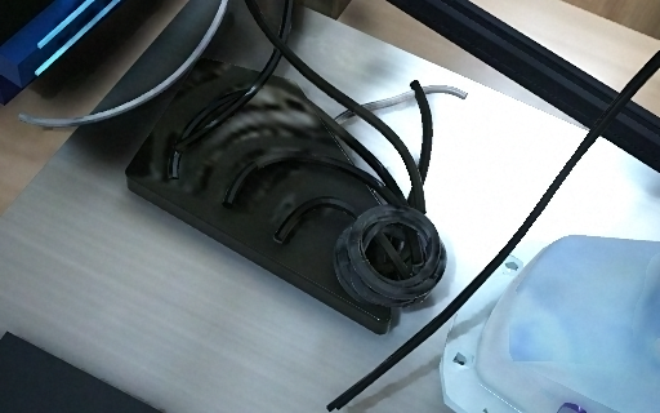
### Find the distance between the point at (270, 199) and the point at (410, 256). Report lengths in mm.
107 mm

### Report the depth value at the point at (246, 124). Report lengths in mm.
873 mm

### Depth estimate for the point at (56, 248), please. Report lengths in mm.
830 mm

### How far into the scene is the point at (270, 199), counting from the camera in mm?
837 mm

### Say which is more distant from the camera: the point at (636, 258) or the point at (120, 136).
the point at (120, 136)

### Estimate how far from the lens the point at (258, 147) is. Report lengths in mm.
862 mm

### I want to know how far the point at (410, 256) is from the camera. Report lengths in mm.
813 mm

